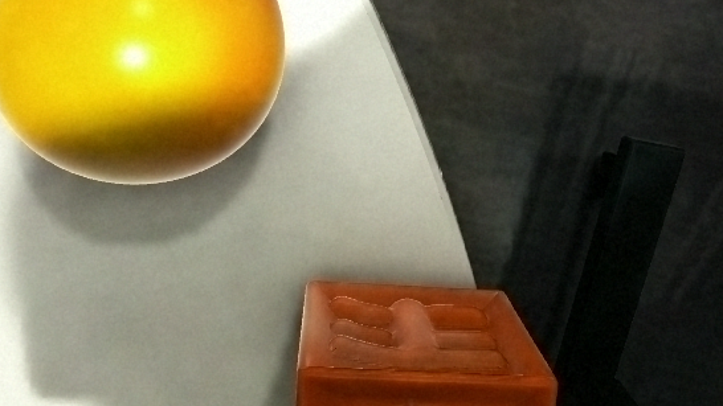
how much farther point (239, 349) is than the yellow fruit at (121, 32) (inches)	3.0
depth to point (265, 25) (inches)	6.2
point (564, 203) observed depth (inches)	38.4
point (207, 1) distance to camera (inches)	5.7
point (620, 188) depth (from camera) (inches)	33.7
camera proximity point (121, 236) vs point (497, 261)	point (121, 236)
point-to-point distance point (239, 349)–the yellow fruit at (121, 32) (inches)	4.1
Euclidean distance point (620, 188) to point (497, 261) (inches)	7.6
